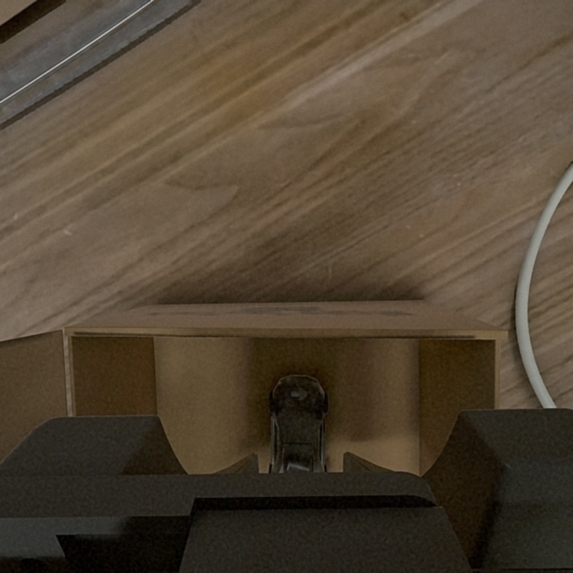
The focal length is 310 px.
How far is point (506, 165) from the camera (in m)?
0.16
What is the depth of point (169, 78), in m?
0.16
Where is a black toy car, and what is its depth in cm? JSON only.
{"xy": [307, 408], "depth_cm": 15.1}
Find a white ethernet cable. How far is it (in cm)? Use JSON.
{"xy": [560, 186], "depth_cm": 15.7}
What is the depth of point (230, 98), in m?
0.16
